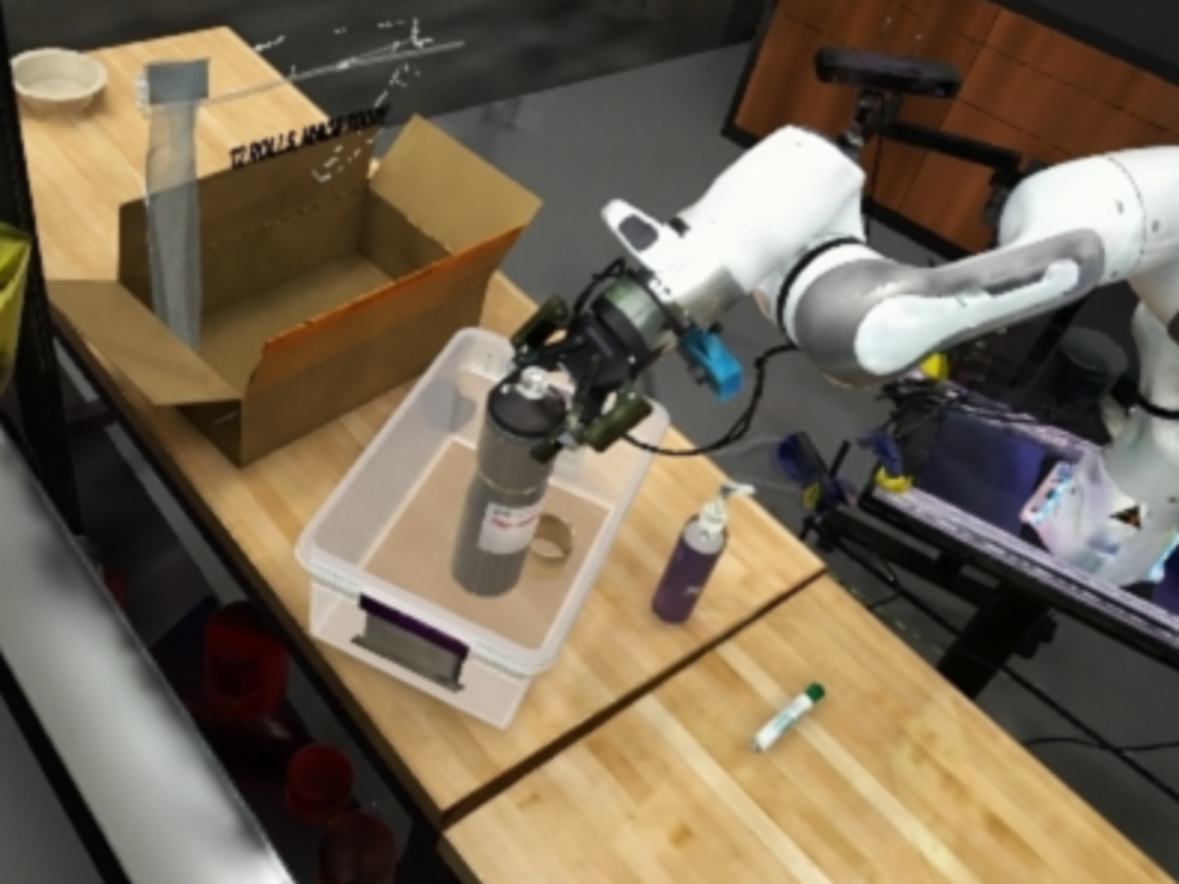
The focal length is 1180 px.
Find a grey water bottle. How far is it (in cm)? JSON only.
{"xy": [474, 569], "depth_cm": 110.8}
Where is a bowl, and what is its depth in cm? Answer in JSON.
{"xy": [37, 81], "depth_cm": 190.5}
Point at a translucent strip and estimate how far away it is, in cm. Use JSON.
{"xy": [177, 150], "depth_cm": 120.9}
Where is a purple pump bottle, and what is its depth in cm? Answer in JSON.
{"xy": [680, 599], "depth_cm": 129.1}
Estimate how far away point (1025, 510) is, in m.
1.591
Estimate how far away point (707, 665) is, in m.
1.297
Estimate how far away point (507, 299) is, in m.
1.707
